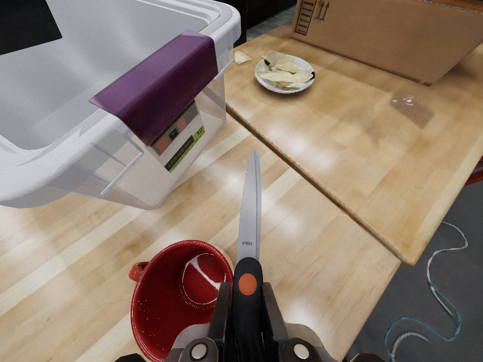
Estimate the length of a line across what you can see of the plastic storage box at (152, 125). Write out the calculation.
Real size: about 21.9 cm
Endpoints: (77, 196), (233, 51)
Apparent size = sqrt((233 - 77)^2 + (196 - 51)^2) = 213 px
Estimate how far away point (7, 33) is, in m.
0.132
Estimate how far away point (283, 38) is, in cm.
44.0
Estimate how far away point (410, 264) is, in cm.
20.6
